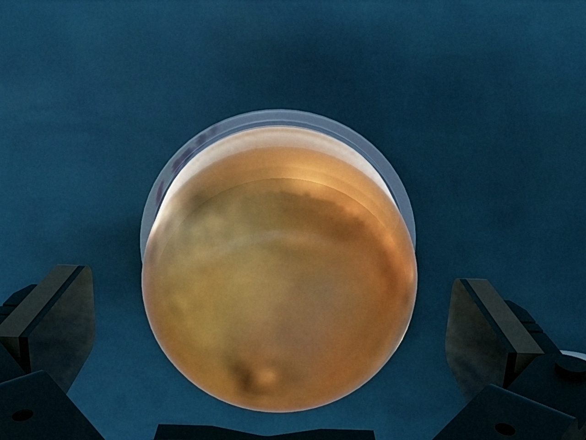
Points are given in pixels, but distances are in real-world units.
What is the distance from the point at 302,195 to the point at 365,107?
0.052 metres

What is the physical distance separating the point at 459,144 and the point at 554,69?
0.114ft

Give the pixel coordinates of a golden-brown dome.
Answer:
(260, 233)

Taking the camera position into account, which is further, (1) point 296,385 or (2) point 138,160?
(2) point 138,160

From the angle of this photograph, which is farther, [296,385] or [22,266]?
[22,266]

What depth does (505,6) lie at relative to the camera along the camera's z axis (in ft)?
0.585

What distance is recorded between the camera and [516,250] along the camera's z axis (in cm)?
20.1

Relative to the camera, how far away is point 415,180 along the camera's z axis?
0.193 metres

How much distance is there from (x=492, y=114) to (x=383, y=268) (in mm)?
69

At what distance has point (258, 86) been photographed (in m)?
0.183

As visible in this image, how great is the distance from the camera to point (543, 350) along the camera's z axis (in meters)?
0.120

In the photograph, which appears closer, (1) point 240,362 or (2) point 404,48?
(1) point 240,362

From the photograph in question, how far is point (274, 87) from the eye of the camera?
0.600 ft

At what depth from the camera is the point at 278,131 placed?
17.6cm

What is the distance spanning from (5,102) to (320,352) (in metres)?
0.116

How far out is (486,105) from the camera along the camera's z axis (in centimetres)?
18.7

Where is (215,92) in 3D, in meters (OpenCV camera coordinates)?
(-0.023, -0.038, 0.183)

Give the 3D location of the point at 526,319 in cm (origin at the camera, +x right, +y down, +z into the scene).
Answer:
(5.0, 2.1, 13.3)
